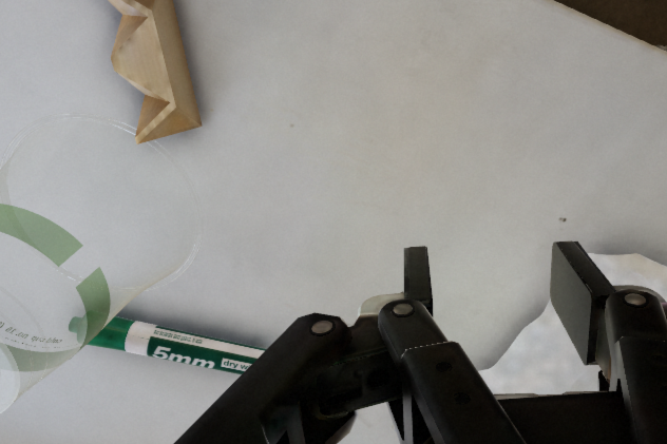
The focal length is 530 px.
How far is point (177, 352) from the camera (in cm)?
28.0
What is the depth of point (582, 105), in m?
0.23
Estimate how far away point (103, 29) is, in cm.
22.0
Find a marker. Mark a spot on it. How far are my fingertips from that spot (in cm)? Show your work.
Where the fingertips would meet: at (488, 269), depth ≈ 17.1 cm
Marker: at (139, 339), depth ≈ 27.8 cm
Ahead = object depth − fingertip depth = 27.8 − 17.1 = 10.7 cm
Right of the fingertips ≈ -16.4 cm
Down from the fingertips ≈ 4.1 cm
Distance = √(ahead² + right² + down²) = √(10.7² + (-16.4)² + 4.1²) = 20.0 cm
